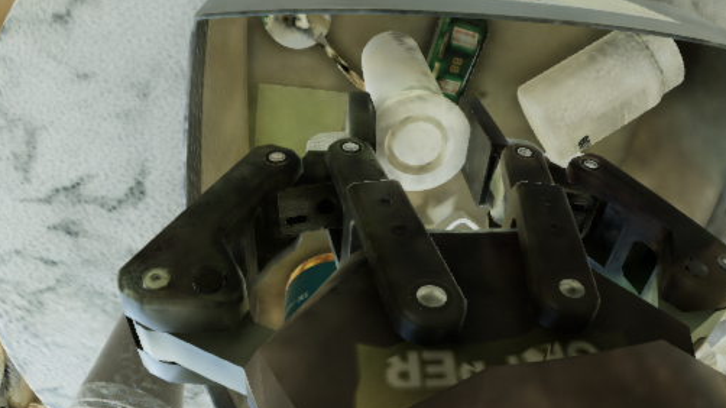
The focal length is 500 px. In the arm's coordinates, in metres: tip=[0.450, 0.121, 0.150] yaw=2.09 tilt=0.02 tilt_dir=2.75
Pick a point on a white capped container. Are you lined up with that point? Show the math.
White capped container: at (405, 68)
Spot straight below the gripper: (388, 59)
Offset right in the picture ≈ -0.001 m
Offset up in the picture ≈ 0.014 m
Picture right, in the arm's axes = (cos(yaw), sin(yaw)) = (cos(2.09), sin(2.09)) = (-0.496, 0.868)
Picture up, in the arm's axes = (-sin(yaw), cos(yaw)) = (-0.868, -0.496)
Move = offset right · picture right + offset up · picture up = -0.001 · (-0.496, 0.868) + 0.014 · (-0.868, -0.496) = (-0.012, -0.008) m
Goal = tip + move = (0.450, 0.121) + (-0.012, -0.008) = (0.438, 0.113) m
Distance to move = √((-0.012)² + (-0.008)²) = 0.014 m
Lined up (within 0.02 m)? 0.014 < 0.02, so yes
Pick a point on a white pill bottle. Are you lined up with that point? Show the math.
White pill bottle: at (586, 113)
Spot straight below the gripper: (388, 59)
Offset right in the picture ≈ 0.111 m
Offset up in the picture ≈ -0.023 m
Picture right, in the arm's axes = (cos(yaw), sin(yaw)) = (cos(2.09), sin(2.09)) = (-0.496, 0.868)
Picture up, in the arm's axes = (-sin(yaw), cos(yaw)) = (-0.868, -0.496)
Move = offset right · picture right + offset up · picture up = 0.111 · (-0.496, 0.868) + (-0.023) · (-0.868, -0.496) = (-0.035, 0.108) m
Goal = tip + move = (0.450, 0.121) + (-0.035, 0.108) = (0.415, 0.229) m
Distance to move = √((-0.035)² + 0.108²) = 0.114 m
Lined up (within 0.02 m)? 0.114 ≥ 0.02, so no
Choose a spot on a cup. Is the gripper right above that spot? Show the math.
Cup: at (126, 398)
Spot straight below the gripper: (388, 59)
Offset right in the picture ≈ -0.155 m
Offset up in the picture ≈ -0.209 m
Picture right, in the arm's axes = (cos(yaw), sin(yaw)) = (cos(2.09), sin(2.09)) = (-0.496, 0.868)
Picture up, in the arm's axes = (-sin(yaw), cos(yaw)) = (-0.868, -0.496)
Move = offset right · picture right + offset up · picture up = -0.155 · (-0.496, 0.868) + (-0.209) · (-0.868, -0.496) = (0.258, -0.031) m
Goal = tip + move = (0.450, 0.121) + (0.258, -0.031) = (0.708, 0.090) m
Distance to move = √(0.258² + (-0.031)²) = 0.260 m
Lined up (within 0.02 m)? 0.260 ≥ 0.02, so no
